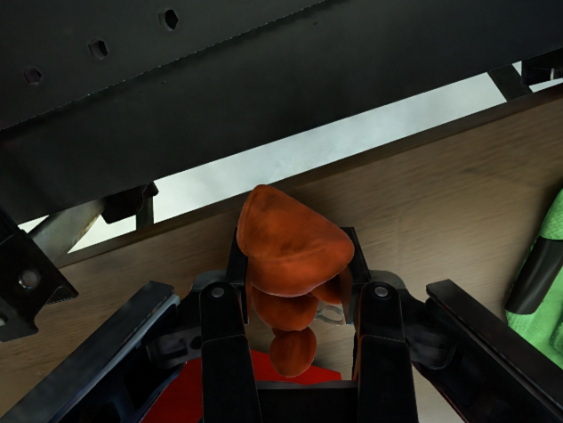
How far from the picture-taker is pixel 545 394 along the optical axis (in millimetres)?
73

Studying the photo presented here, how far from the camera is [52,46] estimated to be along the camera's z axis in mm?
106

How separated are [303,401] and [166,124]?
0.351 ft

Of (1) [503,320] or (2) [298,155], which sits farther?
(2) [298,155]

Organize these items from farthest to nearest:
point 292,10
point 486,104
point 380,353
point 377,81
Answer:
point 486,104
point 377,81
point 292,10
point 380,353

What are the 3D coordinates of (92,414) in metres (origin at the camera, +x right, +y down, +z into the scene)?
(-0.045, 0.048, 0.078)

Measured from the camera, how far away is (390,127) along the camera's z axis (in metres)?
0.856

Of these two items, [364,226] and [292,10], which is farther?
[364,226]

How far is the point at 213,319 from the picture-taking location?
9.5 centimetres

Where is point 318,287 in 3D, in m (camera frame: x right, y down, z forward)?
(0.015, 0.031, 0.136)

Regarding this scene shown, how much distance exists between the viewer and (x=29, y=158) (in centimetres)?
13.6

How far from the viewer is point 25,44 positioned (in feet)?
0.346

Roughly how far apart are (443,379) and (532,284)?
0.341ft

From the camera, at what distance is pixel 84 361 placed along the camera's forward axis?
8.0 cm

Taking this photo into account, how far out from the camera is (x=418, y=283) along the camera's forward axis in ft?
0.599

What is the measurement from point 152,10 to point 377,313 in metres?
0.114

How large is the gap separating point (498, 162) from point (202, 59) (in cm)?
13.2
